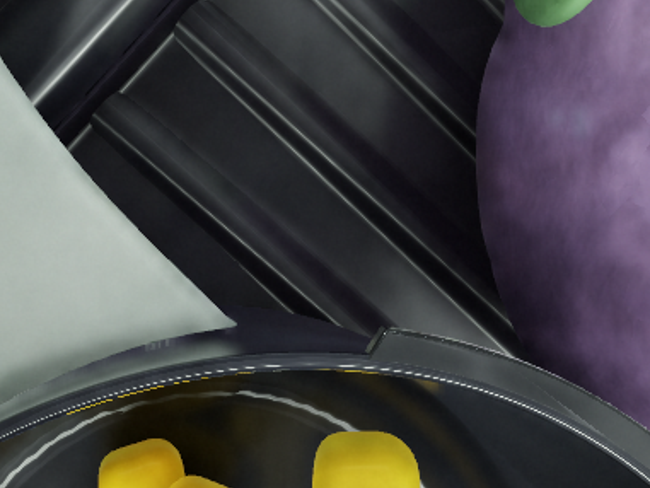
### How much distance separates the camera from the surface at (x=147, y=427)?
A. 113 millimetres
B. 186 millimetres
B. 186 millimetres

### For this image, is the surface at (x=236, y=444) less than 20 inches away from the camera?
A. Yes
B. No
A. Yes

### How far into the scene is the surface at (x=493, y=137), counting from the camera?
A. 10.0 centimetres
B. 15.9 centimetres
B. 15.9 centimetres

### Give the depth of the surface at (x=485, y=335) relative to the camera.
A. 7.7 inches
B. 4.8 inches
A. 7.7 inches

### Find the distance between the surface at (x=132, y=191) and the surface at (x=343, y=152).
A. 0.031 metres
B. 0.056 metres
A. 0.031 metres

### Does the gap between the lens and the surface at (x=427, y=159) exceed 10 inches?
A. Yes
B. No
B. No

